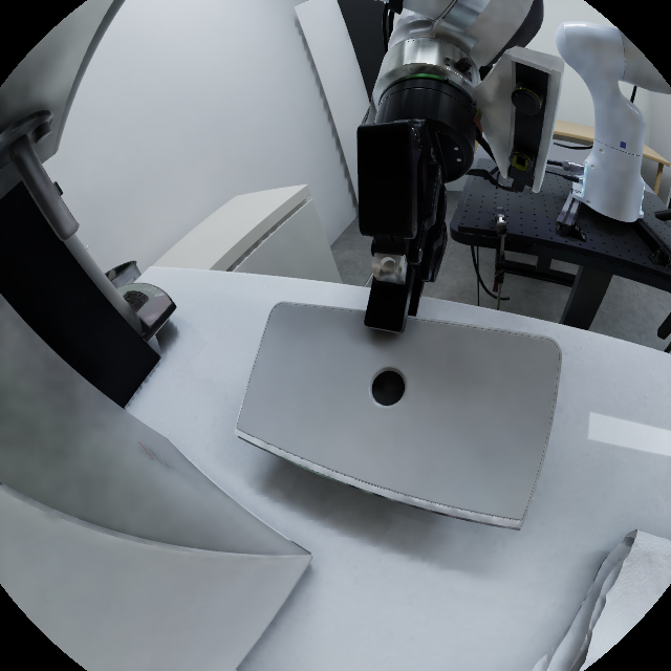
1. how far is it the surface at (451, 408) to the surface at (267, 474)
about 0.149 m
2. Let me know the depth of the surface at (403, 587).
about 0.125 m
3. Distance of the drip tray seen at (408, 415) from the lens?
about 0.138 m
4. Looking at this photo, is the surface at (514, 148) farther from the camera than the surface at (528, 591)? Write 1 for yes and 0 for no.
1
5. depth from camera for the surface at (404, 95)
about 0.136 m
6. Work out how far the surface at (451, 408) is from the camera's viewpoint.
about 0.130 m
